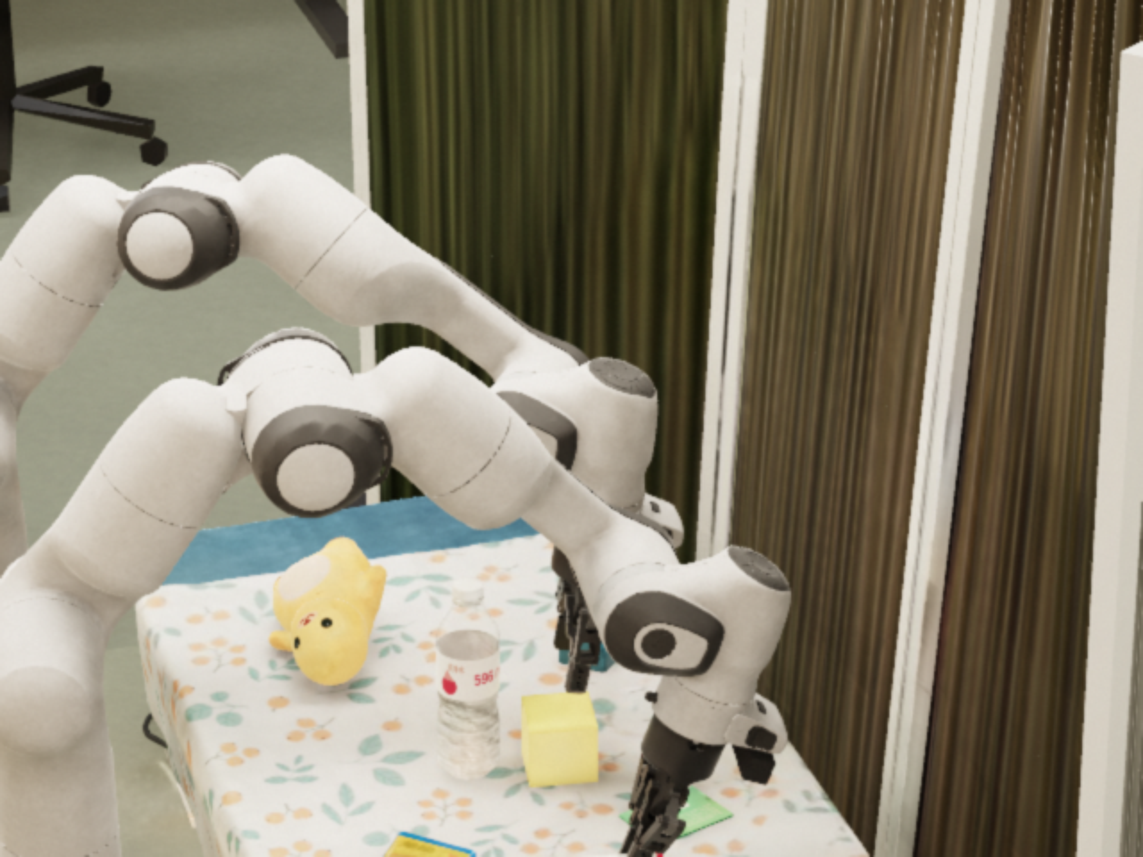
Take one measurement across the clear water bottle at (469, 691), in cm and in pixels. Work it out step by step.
Real size ~ 6.2 cm
Edge pixels: (438, 691), (498, 691)
Size in the image = 498 - 438 = 60 px
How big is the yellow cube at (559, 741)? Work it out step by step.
Real size ~ 9.7 cm
Edge pixels: (557, 692), (562, 785)
Size in the image = sqrt((562 - 557)**2 + (785 - 692)**2) = 93 px
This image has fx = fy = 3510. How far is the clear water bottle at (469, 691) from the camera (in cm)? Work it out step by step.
Distance = focal length * real size / size in the image = 3510 * 6.2 / 60 = 362.7 cm
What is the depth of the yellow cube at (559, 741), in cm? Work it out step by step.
Distance = focal length * real size / size in the image = 3510 * 9.7 / 93 = 366.1 cm
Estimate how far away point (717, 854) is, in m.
3.497
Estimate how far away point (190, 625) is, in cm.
392.3
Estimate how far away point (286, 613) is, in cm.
382.5
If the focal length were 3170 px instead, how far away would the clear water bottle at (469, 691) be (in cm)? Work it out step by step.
Distance = focal length * real size / size in the image = 3170 * 6.2 / 60 = 327.6 cm
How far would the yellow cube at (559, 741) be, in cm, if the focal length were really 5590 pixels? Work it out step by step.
Distance = focal length * real size / size in the image = 5590 * 9.7 / 93 = 583.0 cm
